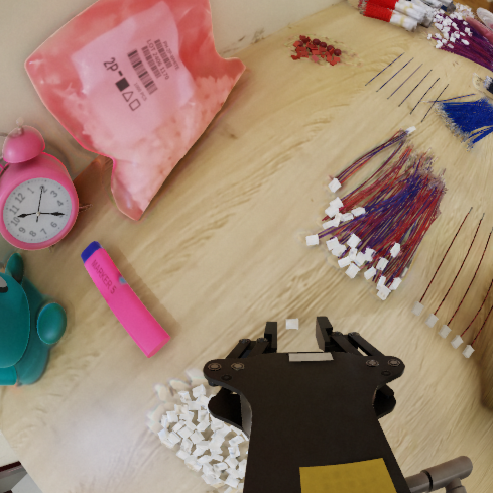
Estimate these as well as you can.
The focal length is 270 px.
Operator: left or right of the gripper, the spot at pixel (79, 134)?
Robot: left
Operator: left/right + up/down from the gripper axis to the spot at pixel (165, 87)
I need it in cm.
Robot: left by 10.7, then up by 18.3
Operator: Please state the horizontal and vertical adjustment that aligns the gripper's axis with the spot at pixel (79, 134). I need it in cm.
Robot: left by 17.7, then up by 14.3
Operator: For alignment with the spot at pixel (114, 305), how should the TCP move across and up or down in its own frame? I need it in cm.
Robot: left by 14.2, then up by 0.5
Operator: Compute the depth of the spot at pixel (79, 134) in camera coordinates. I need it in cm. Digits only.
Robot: 17.7
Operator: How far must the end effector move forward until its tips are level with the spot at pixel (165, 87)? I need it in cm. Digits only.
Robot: 2.9
